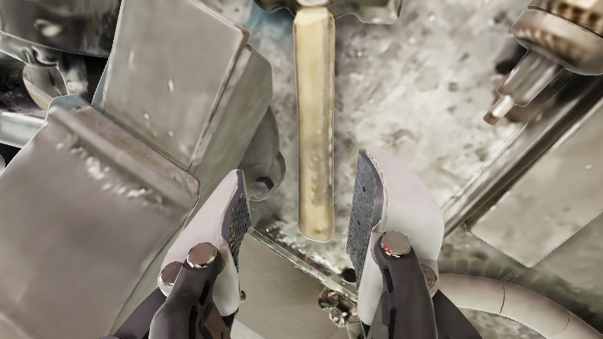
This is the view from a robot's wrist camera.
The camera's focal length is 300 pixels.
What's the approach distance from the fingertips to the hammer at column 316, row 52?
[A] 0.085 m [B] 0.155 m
A
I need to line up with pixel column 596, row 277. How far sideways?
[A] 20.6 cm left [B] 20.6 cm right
B
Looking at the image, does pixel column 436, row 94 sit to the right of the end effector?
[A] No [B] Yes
B
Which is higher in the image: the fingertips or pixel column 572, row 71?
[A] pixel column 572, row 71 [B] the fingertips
A
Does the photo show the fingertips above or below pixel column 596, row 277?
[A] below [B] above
B
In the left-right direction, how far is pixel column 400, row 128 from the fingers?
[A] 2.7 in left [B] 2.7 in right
B
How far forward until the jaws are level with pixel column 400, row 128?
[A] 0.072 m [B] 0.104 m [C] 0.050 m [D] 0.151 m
A
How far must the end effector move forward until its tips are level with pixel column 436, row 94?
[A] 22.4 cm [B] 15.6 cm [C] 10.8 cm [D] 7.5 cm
D
